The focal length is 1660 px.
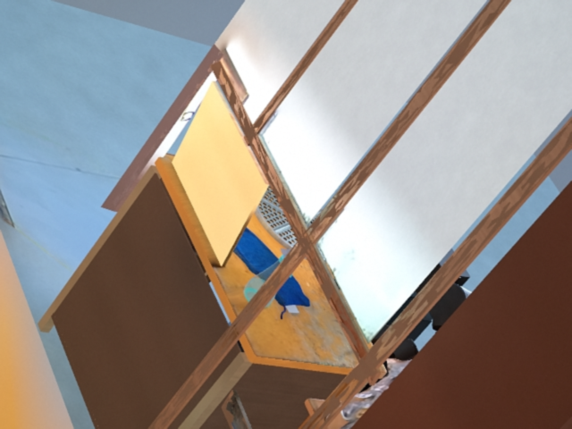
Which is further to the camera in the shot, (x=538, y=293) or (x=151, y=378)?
(x=151, y=378)

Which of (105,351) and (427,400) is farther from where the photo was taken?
(105,351)

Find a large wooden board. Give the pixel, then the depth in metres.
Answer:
(226, 163), 4.298 metres

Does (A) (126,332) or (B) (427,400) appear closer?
(B) (427,400)

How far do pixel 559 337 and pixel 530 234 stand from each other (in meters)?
0.24

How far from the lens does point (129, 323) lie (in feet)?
14.76

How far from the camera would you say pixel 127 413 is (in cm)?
444.4

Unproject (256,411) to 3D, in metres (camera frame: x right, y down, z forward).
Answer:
(-0.075, 0.512, 4.308)

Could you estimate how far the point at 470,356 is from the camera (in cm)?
362.2

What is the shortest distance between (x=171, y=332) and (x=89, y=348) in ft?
1.22

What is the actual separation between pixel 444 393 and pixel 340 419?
0.40 metres

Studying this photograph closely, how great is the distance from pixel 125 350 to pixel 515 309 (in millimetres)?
1335

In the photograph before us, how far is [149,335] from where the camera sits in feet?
14.51

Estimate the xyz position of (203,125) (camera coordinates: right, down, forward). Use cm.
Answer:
(-22.0, -23.6, 440.6)

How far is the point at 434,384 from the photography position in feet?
12.11

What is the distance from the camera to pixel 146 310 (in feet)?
14.60

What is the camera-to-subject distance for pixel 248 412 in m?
4.30

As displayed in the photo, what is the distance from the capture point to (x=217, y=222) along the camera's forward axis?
14.201ft
